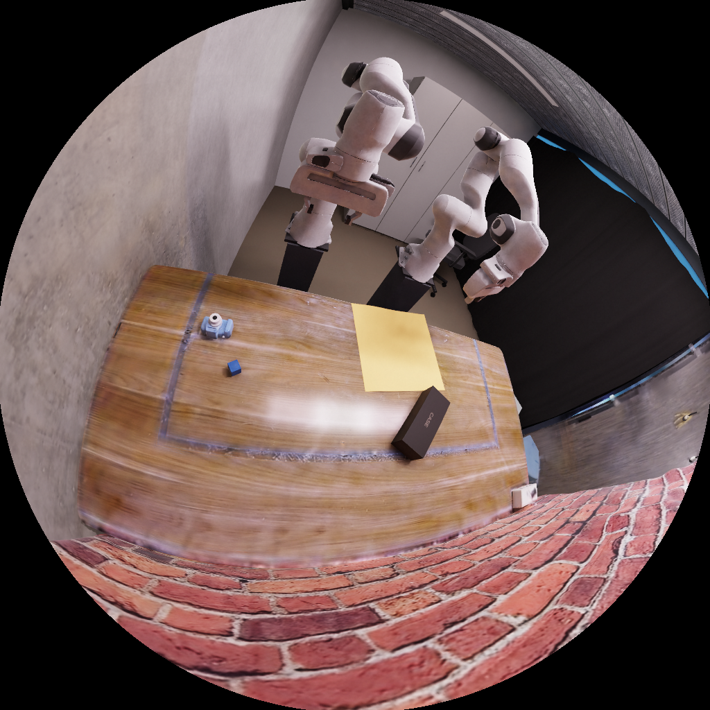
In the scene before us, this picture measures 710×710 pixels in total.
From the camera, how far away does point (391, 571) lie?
0.360 meters

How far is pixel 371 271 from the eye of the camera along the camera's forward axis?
2.336 m

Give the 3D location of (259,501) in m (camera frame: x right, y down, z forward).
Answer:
(-0.202, 0.311, 0.433)

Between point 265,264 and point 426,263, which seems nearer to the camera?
point 426,263

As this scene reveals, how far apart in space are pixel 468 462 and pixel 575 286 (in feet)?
6.447

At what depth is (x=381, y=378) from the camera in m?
0.705

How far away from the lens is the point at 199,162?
23.25 inches

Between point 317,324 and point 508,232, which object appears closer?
point 508,232

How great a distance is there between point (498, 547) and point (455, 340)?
75.9 centimetres

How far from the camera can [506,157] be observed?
46.4 cm

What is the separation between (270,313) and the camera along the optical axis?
0.656 metres

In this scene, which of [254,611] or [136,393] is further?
[136,393]

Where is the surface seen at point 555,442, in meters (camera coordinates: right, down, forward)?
(1.712, 0.742, 1.524)

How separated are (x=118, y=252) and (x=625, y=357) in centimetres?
264.7

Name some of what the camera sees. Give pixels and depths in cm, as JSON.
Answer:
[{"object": "black box", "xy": [408, 443], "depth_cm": 57.9}, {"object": "yellow sheet", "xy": [401, 339], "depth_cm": 81.0}]

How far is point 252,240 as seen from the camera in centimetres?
191.3

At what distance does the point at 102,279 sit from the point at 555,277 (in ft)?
9.253

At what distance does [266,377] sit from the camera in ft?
1.874
